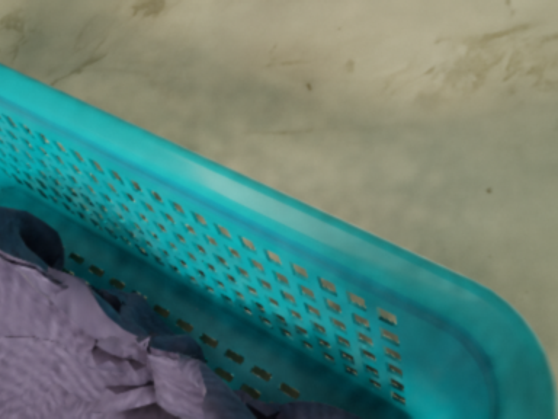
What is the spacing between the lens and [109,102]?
0.384 metres

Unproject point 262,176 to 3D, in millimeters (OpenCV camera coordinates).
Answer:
(-8, -17, 329)

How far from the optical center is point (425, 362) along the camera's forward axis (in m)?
0.199

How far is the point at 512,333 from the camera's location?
158 millimetres

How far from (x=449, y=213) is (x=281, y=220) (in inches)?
4.90

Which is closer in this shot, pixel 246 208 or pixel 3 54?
pixel 246 208

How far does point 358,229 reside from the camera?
7.25 inches

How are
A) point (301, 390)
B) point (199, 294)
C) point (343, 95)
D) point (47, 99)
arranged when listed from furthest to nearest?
point (343, 95), point (199, 294), point (301, 390), point (47, 99)

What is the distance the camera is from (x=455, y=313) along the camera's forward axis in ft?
0.541

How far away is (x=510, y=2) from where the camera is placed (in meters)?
0.326

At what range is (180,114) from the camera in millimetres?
363

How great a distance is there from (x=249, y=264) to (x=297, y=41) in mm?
173

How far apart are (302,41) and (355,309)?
0.200 metres

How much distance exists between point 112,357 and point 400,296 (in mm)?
123

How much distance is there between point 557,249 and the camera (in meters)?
0.268

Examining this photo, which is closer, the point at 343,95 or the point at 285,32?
the point at 343,95

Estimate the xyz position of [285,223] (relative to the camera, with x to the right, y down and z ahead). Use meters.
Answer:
(0.002, 0.004, 0.191)
